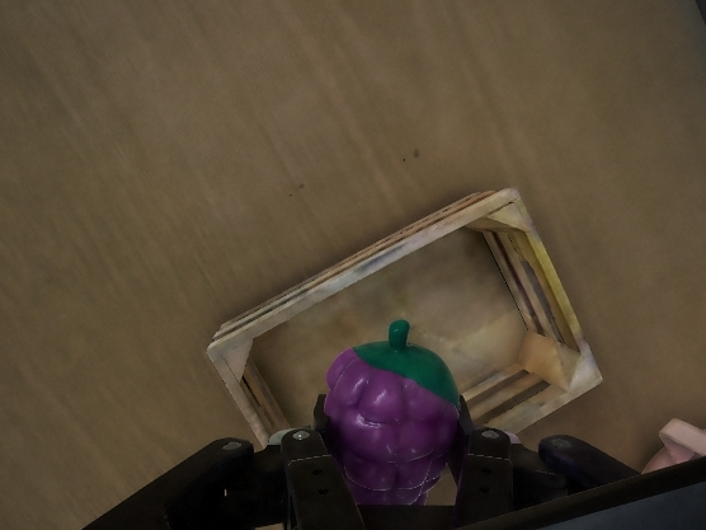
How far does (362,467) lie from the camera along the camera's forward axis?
0.159 metres

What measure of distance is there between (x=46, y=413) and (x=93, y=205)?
0.112 m

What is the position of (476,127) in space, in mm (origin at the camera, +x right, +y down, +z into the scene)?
(73, -81, 285)

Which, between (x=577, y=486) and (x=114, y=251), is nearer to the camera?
(x=577, y=486)

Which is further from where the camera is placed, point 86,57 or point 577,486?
point 86,57

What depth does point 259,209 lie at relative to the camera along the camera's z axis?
0.891ft

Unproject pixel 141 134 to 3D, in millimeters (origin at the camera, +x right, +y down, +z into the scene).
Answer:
(-110, -68, 259)

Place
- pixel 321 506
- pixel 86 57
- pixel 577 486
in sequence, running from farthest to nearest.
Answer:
1. pixel 86 57
2. pixel 577 486
3. pixel 321 506

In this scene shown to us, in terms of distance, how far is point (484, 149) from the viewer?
0.941 ft

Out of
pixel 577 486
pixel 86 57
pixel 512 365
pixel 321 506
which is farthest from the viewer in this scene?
pixel 512 365

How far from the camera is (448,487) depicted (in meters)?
0.303

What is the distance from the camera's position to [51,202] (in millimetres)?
256

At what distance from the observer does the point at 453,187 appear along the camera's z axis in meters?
0.286

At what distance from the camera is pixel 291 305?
0.714 feet

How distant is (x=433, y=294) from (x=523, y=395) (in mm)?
73

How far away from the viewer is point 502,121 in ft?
0.941

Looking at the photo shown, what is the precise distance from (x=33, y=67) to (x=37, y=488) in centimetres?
21.6

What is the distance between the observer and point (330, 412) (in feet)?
0.544

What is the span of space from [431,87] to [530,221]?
103 millimetres

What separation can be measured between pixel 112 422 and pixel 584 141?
316 millimetres

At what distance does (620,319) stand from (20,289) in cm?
34.5

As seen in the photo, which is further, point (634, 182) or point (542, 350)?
point (634, 182)

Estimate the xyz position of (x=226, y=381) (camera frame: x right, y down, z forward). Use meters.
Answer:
(-0.054, 0.050, 0.217)
